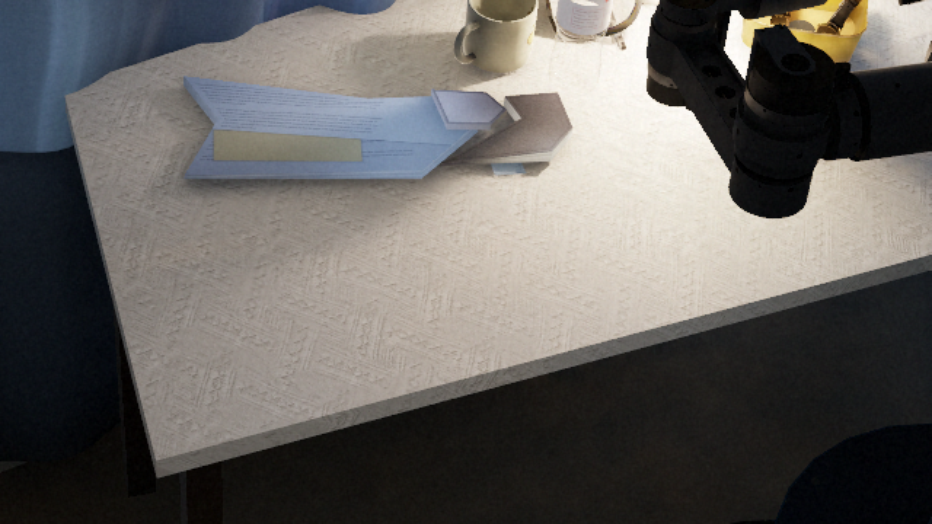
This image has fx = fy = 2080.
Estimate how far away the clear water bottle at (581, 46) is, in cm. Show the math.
Actual size ≈ 5.7 cm
Opposite edges: (554, 43), (601, 49)
Size in the image = √((601 − 554)² + (49 − 43)²) = 47 px
Depth = focal length × actual size ÷ size in the image = 2080 × 5.7 ÷ 47 = 252.3 cm
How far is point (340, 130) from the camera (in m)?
2.499
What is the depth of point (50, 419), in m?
2.964
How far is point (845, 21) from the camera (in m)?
2.681
